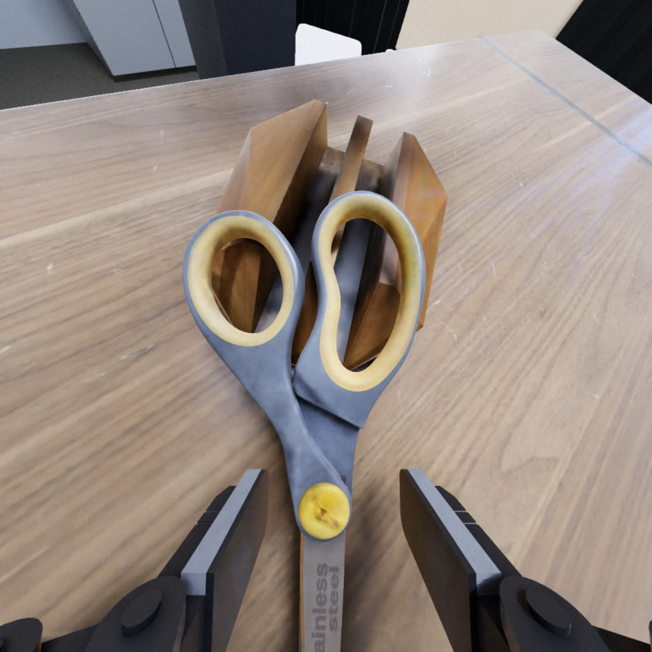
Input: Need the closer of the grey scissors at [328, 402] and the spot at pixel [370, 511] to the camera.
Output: the grey scissors at [328, 402]
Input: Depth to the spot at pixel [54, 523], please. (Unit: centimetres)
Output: 8.0 cm
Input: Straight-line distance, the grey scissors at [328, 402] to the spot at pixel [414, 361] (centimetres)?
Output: 7.8 cm
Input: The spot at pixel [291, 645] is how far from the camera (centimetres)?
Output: 8.0 cm
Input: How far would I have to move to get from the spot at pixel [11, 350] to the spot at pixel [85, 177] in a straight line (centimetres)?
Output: 11.2 cm
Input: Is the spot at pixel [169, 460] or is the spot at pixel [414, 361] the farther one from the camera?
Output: the spot at pixel [414, 361]
